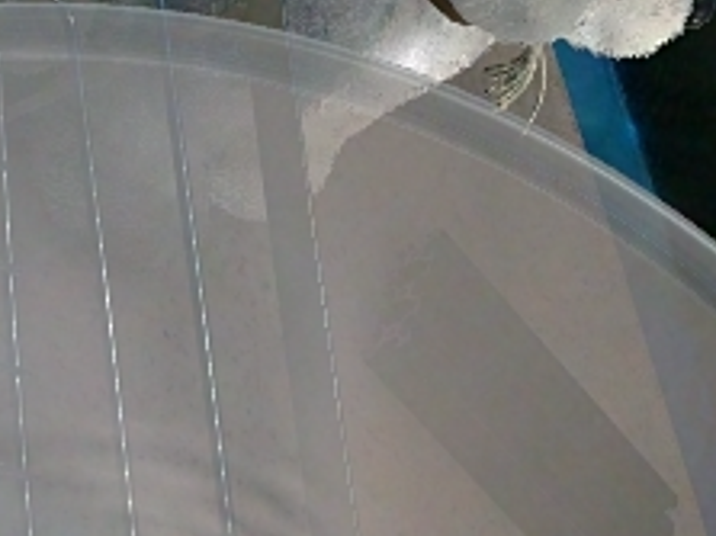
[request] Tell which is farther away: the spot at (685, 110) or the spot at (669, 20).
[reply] The spot at (685, 110).
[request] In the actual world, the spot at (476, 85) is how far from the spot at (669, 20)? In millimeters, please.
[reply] Around 261 mm.
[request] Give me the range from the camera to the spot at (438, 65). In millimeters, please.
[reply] Around 654 mm.
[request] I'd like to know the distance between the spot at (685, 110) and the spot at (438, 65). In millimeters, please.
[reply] Around 368 mm.
